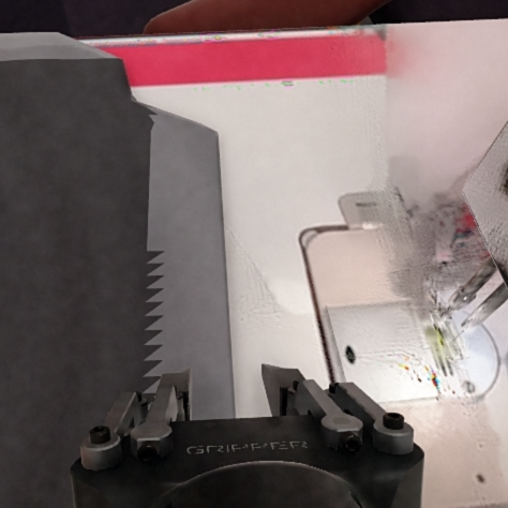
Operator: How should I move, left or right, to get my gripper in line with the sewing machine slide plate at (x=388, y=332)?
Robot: right
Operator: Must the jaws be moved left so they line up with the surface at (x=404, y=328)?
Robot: no
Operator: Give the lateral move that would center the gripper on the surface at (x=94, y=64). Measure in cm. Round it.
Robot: left: 10 cm
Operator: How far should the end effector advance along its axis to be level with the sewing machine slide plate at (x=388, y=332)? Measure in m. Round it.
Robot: 0.03 m
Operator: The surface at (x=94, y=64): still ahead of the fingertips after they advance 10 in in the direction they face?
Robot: no
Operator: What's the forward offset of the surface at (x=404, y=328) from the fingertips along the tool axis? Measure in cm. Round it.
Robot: 3 cm
